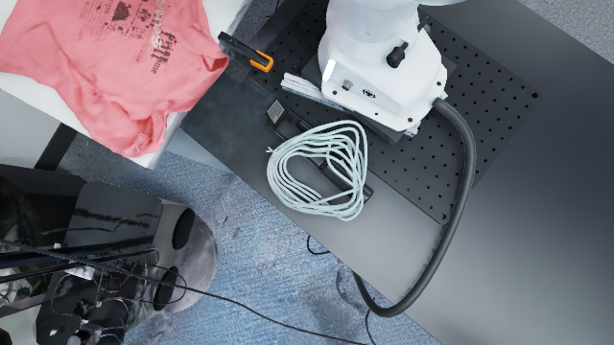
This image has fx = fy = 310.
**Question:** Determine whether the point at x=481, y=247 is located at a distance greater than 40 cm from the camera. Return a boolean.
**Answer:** True

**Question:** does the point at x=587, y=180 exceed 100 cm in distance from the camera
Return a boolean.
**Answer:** False

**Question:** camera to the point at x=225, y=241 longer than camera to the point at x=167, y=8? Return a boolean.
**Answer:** True

